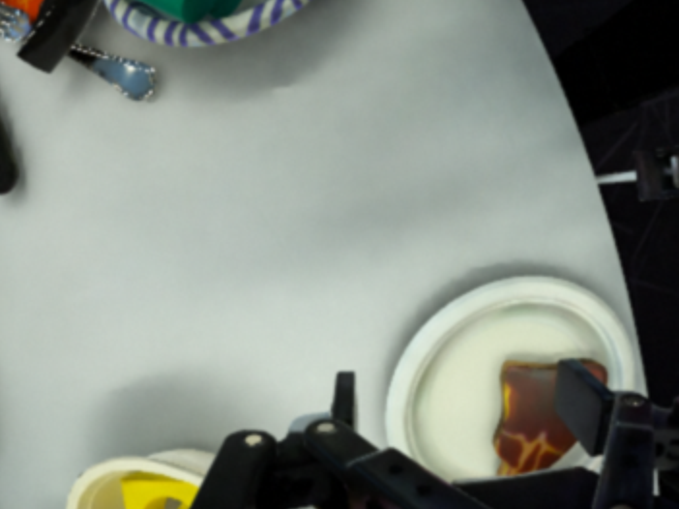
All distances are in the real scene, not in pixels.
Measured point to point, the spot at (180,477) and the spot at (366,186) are 176 millimeters apart.
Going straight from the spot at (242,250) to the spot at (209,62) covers 109 millimeters.
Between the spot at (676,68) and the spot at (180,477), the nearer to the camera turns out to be the spot at (180,477).
